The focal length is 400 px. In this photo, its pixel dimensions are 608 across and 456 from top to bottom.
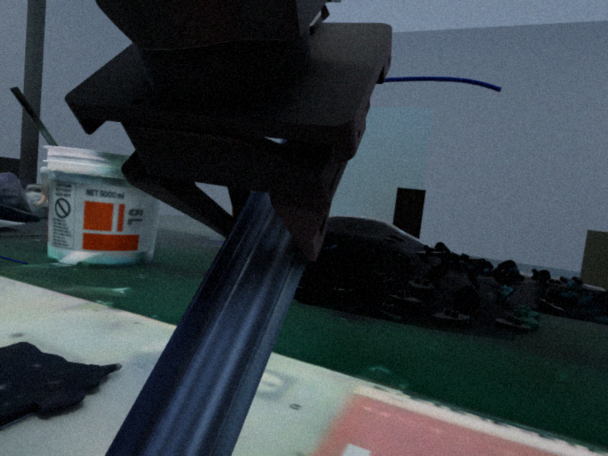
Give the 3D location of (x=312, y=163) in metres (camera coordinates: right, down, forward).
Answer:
(0.003, -0.020, 0.124)

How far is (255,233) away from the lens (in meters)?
0.186

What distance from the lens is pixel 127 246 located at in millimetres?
724

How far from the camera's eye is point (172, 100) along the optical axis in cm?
12.4

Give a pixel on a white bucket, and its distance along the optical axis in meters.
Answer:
[76, 180], 0.675 meters

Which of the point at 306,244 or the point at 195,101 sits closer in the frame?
the point at 195,101

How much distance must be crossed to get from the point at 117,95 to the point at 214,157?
0.126ft

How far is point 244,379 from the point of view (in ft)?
0.536

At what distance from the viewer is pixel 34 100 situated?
133.9cm

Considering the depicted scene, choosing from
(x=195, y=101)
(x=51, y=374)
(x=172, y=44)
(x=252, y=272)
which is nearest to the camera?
(x=172, y=44)

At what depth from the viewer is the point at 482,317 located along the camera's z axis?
62.0 cm

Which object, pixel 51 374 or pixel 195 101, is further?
pixel 51 374

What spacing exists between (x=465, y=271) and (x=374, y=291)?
19.5cm

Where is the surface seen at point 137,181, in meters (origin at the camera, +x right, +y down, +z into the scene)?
(-0.064, -0.018, 0.152)

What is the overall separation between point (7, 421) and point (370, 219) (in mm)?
731

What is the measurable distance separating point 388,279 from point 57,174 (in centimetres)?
59.5

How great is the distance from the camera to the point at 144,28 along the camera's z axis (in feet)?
0.322

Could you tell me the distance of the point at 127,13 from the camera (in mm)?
97
